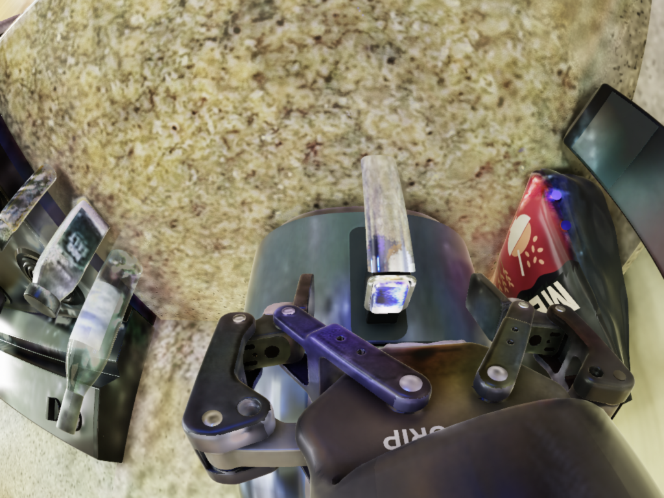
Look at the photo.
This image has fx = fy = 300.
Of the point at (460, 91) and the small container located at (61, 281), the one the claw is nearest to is the point at (460, 91).
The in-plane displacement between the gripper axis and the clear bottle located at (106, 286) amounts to 0.37 meters to the left and 0.10 meters down.
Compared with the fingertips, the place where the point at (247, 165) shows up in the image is higher.
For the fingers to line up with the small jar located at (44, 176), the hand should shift 0.42 meters to the left.
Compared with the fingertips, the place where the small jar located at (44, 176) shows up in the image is higher.
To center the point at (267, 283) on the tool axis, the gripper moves 0.10 meters to the left and 0.05 meters down.
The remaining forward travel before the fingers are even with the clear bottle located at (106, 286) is 0.16 meters.
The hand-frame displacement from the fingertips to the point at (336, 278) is 0.03 meters to the left, 0.04 meters down and 0.08 meters forward.
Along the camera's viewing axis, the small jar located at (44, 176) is 0.27 meters out.
